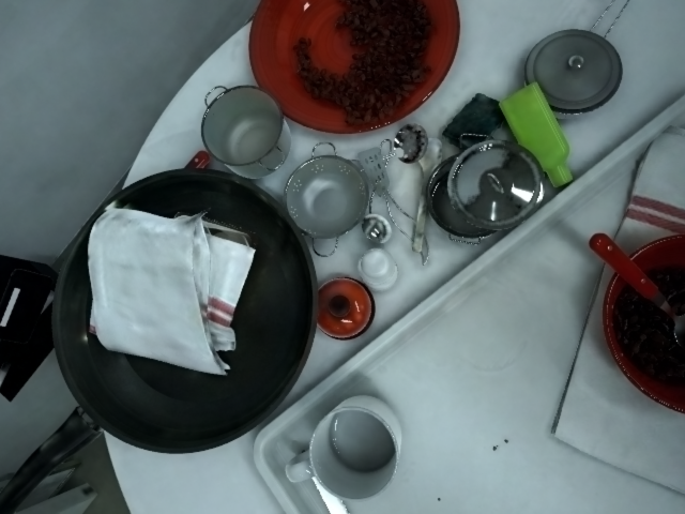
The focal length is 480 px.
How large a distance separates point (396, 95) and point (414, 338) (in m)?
0.278

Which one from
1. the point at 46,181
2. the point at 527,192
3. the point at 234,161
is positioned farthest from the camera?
the point at 46,181

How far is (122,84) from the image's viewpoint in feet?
2.260

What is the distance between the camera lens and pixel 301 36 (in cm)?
62.3

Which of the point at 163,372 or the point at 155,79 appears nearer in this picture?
the point at 163,372

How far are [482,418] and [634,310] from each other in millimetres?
188

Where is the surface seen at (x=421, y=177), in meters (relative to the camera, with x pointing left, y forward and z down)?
(-0.092, 0.571, -0.094)

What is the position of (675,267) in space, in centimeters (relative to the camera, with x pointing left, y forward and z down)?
(-33.4, 49.6, 1.0)

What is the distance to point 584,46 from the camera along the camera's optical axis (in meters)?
0.534

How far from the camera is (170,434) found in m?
0.530

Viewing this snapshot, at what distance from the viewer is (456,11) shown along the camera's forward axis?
0.573 m

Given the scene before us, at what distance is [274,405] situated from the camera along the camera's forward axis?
0.492m

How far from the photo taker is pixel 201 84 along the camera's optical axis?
63.5 cm

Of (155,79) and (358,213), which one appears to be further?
(155,79)

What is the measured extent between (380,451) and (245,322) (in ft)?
0.681

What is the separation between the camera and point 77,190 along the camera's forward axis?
0.743 m

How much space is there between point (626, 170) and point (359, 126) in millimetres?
296
